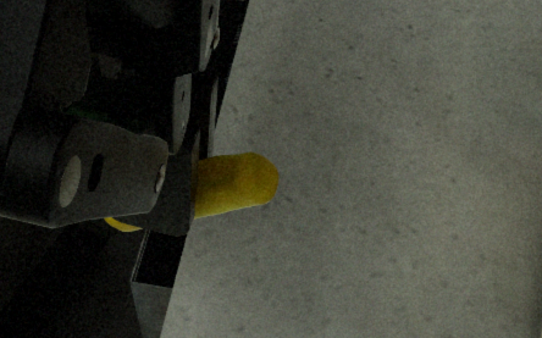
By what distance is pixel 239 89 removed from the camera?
28.5 centimetres

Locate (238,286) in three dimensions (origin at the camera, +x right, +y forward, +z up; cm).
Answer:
(-1.1, 23.0, -3.9)

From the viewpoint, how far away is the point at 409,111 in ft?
0.93

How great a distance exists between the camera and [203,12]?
109 millimetres

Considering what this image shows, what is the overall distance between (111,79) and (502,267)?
16.2 cm

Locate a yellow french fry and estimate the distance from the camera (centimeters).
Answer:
(224, 189), 16.4 centimeters

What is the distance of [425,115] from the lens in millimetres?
284

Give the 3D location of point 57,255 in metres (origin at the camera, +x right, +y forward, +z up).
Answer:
(-0.346, 1.123, -0.141)

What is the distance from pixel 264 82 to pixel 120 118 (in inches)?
6.62

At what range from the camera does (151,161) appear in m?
0.12

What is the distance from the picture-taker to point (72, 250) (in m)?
1.13

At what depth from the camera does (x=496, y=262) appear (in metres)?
0.24

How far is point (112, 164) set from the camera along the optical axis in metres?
0.09
